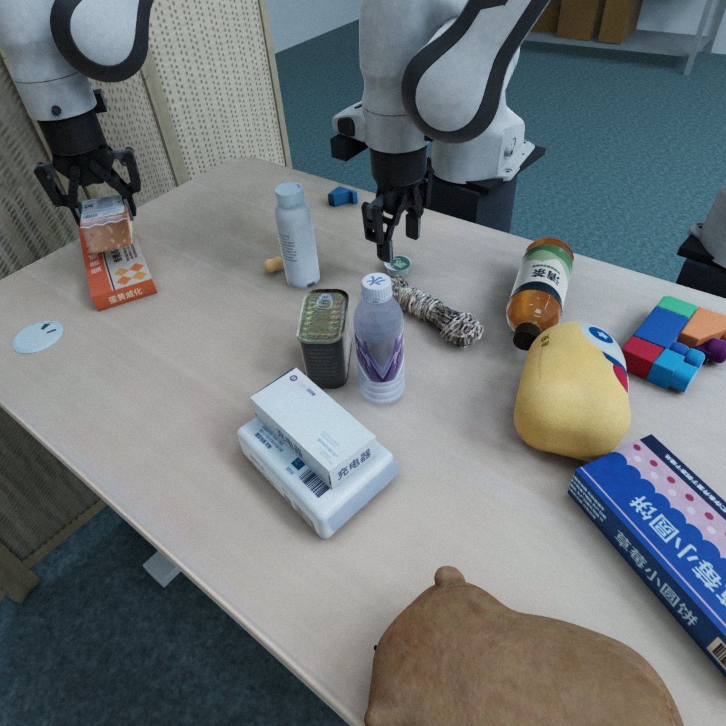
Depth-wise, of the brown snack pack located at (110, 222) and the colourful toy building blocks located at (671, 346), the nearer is the colourful toy building blocks.
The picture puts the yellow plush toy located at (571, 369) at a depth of fifty-six centimetres.
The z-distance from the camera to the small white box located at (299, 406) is fifty-seven centimetres.
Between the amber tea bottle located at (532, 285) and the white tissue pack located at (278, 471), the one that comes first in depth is the white tissue pack.
